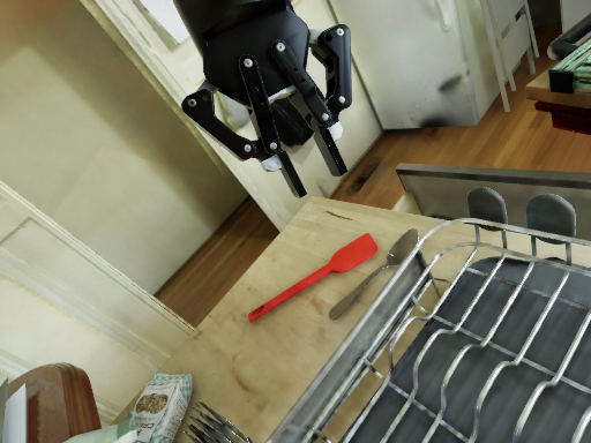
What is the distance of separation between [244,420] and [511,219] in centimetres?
58.5

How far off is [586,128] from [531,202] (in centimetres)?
47.4

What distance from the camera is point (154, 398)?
0.539 m

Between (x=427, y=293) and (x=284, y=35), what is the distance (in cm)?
37.5

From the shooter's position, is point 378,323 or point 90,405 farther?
point 90,405

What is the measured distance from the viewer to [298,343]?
20.68 inches

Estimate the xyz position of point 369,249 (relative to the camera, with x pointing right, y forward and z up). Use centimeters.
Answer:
(12.5, 57.5, -4.7)

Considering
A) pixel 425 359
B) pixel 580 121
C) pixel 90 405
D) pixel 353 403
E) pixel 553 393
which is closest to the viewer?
pixel 553 393

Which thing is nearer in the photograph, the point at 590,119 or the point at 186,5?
the point at 186,5

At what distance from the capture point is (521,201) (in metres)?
0.606

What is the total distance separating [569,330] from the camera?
0.334m

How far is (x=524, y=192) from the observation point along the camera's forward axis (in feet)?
1.924

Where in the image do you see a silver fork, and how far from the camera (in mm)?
[237, 438], 279 mm

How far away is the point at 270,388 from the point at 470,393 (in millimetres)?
270

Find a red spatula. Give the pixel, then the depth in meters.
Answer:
(341, 257), 0.593 meters

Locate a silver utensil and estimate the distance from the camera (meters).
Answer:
(399,245), 0.543 meters

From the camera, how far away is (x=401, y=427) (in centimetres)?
34.5

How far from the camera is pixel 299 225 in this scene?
0.742 m

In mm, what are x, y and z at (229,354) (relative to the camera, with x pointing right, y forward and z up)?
(-113, 584, -227)

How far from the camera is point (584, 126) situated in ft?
2.098
